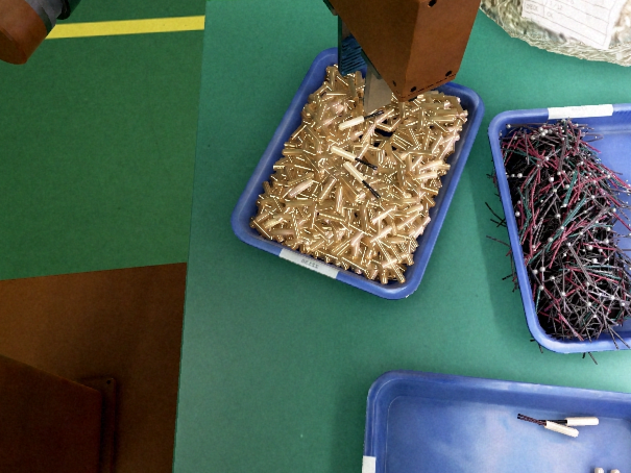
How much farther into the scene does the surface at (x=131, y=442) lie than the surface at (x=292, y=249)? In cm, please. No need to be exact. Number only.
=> 42
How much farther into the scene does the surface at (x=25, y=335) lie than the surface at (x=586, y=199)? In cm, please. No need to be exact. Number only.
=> 51
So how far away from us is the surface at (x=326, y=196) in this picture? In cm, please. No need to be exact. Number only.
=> 48
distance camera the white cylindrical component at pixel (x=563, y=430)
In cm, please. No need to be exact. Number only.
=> 42
